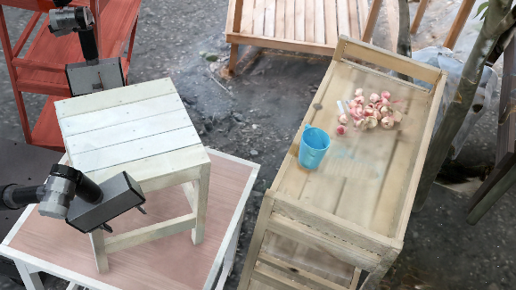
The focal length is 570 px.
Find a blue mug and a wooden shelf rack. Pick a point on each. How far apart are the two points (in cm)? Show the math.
Blue mug: at (315, 138), depth ≈ 177.8 cm
Wooden shelf rack: at (352, 186), depth ≈ 176.7 cm
Gap across the image ≈ 18.7 cm
Depth gap = 177.8 − 176.7 = 1.1 cm
Straight-line distance = √(gap across the image² + depth gap²) = √(18.7² + 1.1²) = 18.7 cm
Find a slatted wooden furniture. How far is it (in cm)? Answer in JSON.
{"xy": [239, 15], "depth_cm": 285.4}
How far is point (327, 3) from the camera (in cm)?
318.2
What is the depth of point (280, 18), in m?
3.05
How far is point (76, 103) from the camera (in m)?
1.45
